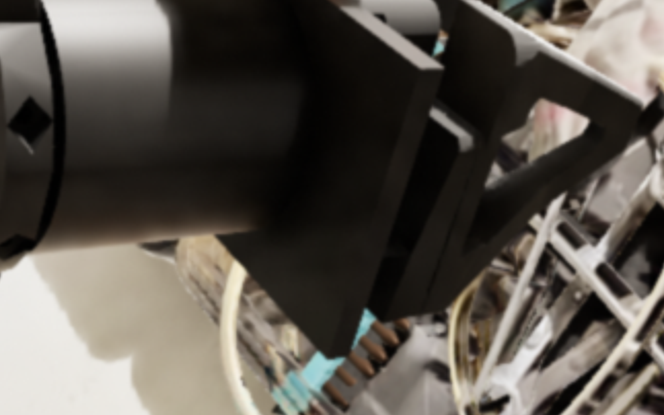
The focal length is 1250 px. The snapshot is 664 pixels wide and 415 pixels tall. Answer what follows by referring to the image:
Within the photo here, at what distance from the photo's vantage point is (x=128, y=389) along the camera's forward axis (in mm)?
581

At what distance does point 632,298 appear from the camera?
1.291 feet

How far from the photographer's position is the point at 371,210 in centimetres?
23.6

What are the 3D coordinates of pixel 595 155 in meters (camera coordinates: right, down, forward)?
(0.063, -0.013, 0.304)

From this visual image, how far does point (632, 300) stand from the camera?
0.393 meters

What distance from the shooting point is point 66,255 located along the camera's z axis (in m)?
0.658

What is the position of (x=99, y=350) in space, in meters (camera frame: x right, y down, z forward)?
(-0.113, 0.070, 0.607)

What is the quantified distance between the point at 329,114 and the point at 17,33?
0.064m

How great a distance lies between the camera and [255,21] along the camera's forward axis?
0.798ft

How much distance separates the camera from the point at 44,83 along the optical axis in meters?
0.210

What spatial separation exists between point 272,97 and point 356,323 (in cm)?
4.8

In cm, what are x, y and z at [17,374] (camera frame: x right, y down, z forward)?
(-16.1, 8.6, 63.8)

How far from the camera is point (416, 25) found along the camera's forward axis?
9.94 inches

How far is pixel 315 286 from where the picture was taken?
0.253 meters

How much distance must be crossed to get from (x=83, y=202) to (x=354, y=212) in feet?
0.169
